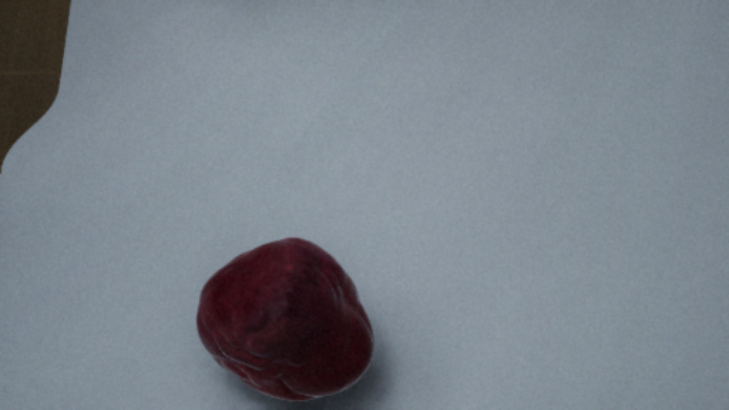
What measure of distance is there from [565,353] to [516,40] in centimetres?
24.0

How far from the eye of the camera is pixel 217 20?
114.0cm

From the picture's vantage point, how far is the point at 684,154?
1.047 meters

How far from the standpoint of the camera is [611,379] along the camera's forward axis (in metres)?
0.934

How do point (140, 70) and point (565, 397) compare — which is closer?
point (565, 397)

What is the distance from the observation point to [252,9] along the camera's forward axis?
114.6 centimetres

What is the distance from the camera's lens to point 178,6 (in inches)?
45.28

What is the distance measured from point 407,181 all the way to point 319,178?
0.154 ft

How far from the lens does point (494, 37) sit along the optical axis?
3.681ft

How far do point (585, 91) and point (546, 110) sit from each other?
0.027 meters

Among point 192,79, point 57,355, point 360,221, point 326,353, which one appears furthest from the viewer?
point 192,79

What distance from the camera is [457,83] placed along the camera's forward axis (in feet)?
3.588

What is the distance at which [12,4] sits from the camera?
242.6cm

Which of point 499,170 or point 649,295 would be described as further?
point 499,170

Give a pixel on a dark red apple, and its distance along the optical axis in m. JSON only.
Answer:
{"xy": [275, 333], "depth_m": 0.879}

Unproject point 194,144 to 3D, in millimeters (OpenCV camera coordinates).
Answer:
(-92, -33, 1062)

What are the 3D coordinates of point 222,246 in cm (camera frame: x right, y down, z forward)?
(-7.3, 2.2, 100.5)

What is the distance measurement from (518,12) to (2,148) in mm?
1206
